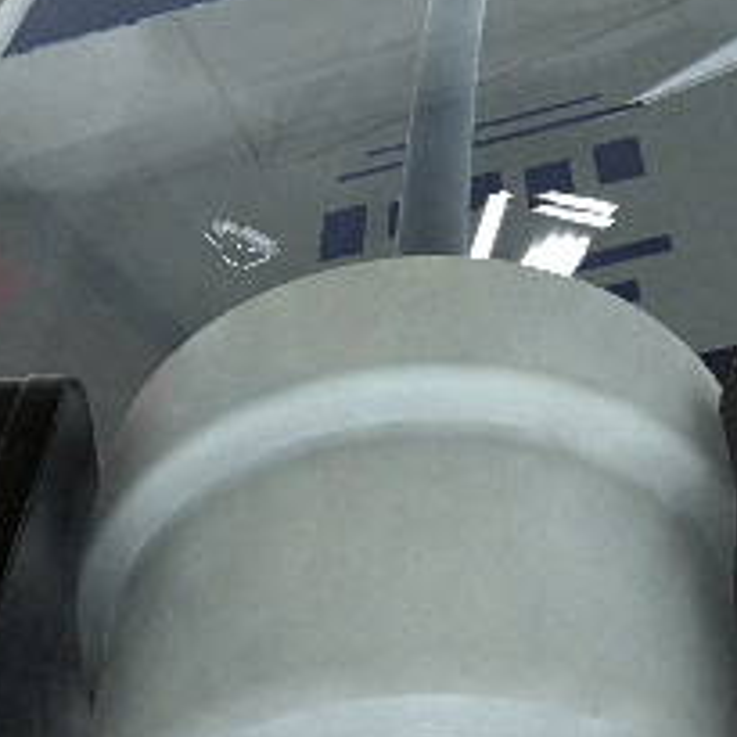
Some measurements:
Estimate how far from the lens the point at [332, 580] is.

6.0 centimetres

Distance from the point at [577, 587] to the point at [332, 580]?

0.9 centimetres

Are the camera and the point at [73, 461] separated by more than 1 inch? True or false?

true

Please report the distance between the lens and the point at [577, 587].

6.0 centimetres

